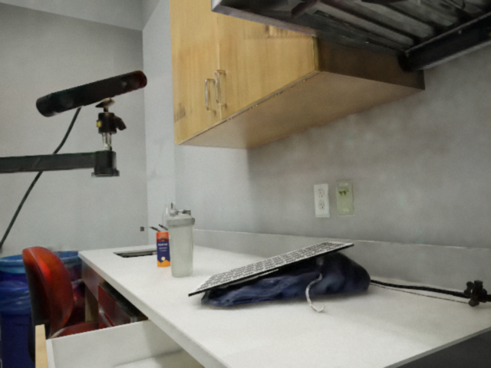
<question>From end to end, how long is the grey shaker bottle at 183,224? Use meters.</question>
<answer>roughly 0.217 metres</answer>
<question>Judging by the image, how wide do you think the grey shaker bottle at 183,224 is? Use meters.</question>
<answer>roughly 0.082 metres</answer>
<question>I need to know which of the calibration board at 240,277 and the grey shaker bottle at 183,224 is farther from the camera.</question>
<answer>the grey shaker bottle</answer>
